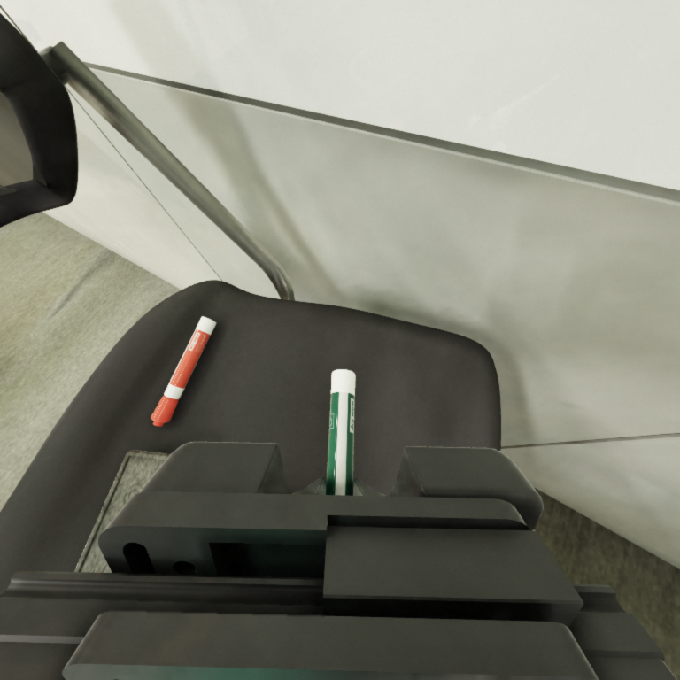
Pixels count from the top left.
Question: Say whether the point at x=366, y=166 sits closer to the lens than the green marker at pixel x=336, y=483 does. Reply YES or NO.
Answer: NO

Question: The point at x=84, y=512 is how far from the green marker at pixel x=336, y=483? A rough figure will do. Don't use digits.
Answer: twenty-eight centimetres

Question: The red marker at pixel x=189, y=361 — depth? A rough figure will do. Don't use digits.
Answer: twenty-seven centimetres

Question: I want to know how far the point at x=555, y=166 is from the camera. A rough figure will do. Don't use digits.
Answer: sixteen centimetres

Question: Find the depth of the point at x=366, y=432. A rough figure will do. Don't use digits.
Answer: twenty-four centimetres

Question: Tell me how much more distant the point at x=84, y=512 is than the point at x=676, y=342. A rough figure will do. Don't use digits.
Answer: three centimetres

